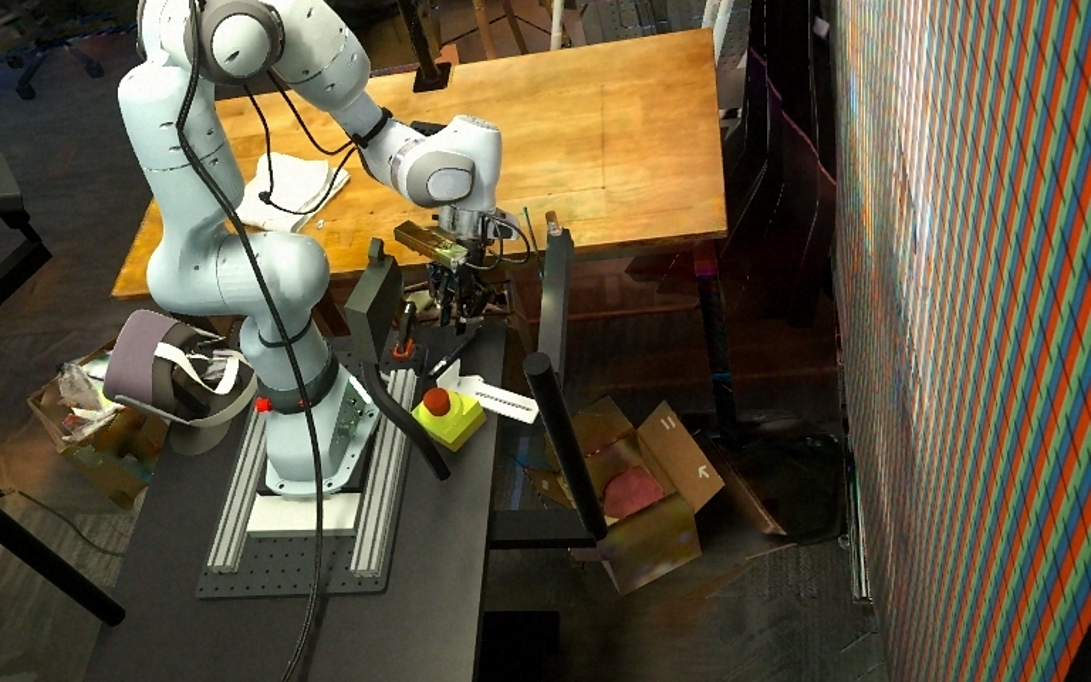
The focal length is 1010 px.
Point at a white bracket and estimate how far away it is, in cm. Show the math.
Pixel: (446, 380)
Opposite edges: (444, 371), (536, 413)
Size in pixels = sqrt((536 - 444)^2 + (413 - 371)^2) = 101 px
True size ≈ 17.2 cm
Depth = focal length * true size / size in pixels = 1010 * 17.2 / 101 = 172.0 cm
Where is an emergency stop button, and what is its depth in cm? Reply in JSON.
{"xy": [442, 421], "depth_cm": 155.8}
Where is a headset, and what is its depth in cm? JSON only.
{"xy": [147, 331], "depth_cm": 163.7}
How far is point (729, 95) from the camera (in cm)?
292.7
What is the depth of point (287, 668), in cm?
137.9
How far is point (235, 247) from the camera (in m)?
1.339
